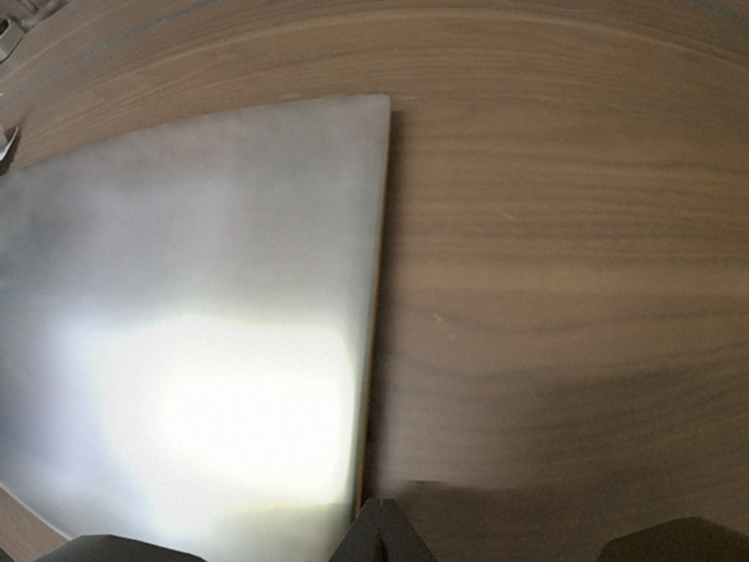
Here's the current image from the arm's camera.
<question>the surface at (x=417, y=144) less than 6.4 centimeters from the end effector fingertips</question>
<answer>Nope.</answer>
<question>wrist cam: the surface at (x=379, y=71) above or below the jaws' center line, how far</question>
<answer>Estimate: 17.2 centimeters up.</answer>
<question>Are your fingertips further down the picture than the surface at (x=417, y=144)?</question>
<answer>Yep.</answer>
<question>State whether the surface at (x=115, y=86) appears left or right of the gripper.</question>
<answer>Pretty sure it's left.</answer>
